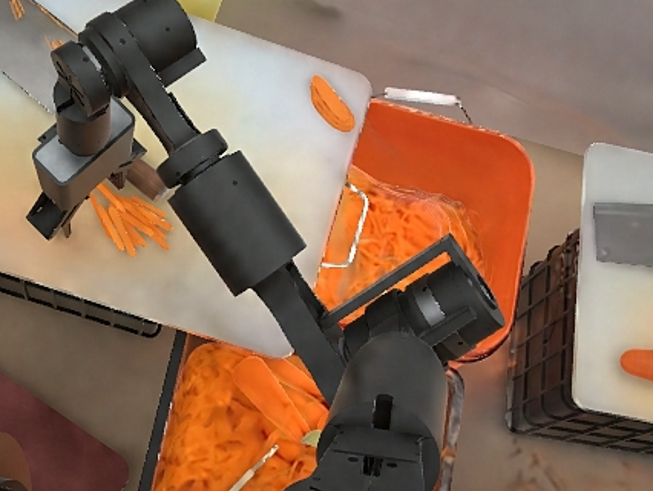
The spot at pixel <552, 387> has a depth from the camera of 1.52m.
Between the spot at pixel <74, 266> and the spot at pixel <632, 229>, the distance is 0.71m.
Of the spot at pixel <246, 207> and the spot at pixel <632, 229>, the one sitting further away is the spot at pixel <632, 229>.
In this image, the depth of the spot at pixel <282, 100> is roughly 1.29m.
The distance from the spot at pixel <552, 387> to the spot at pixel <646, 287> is 0.20m.
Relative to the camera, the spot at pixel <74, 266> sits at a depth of 1.19m.
